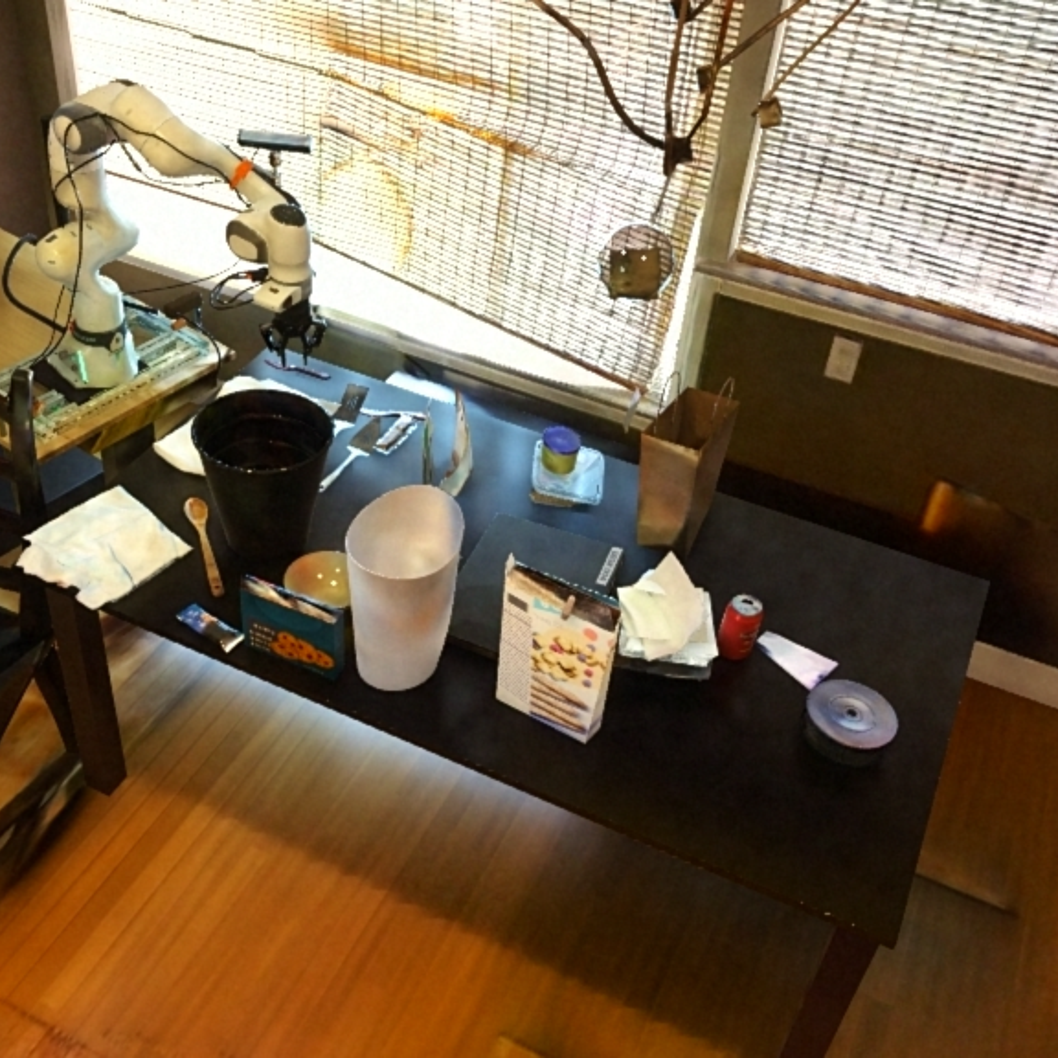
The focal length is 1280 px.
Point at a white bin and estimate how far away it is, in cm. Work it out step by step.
Location: (390, 551)
Edges: (405, 487), (405, 688)
Apparent size = 688 - 487 = 201 px
Actual size ≈ 36.7 cm
Distance = focal length × actual size / apparent size = 1280 × 36.7 / 201 = 233.7 cm
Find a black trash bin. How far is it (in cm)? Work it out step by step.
Location: (281, 456)
Edges: (262, 389), (262, 561)
Apparent size = 561 - 389 = 172 px
Actual size ≈ 34.6 cm
Distance = focal length × actual size / apparent size = 1280 × 34.6 / 172 = 257.5 cm
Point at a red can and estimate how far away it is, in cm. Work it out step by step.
Location: (744, 629)
Edges: (728, 659), (750, 595)
Apparent size = √((750 - 728)² + (659 - 595)²) = 68 px
Actual size ≈ 13.0 cm
Distance = focal length × actual size / apparent size = 1280 × 13.0 / 68 = 244.7 cm
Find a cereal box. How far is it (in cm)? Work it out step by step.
Location: (535, 662)
Edges: (501, 639), (613, 660)
Apparent size = √((613 - 501)² + (660 - 639)²) = 114 px
Actual size ≈ 19.7 cm
Distance = focal length × actual size / apparent size = 1280 × 19.7 / 114 = 221.2 cm
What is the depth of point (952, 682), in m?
2.419
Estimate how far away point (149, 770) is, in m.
3.109
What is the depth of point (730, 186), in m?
2.993
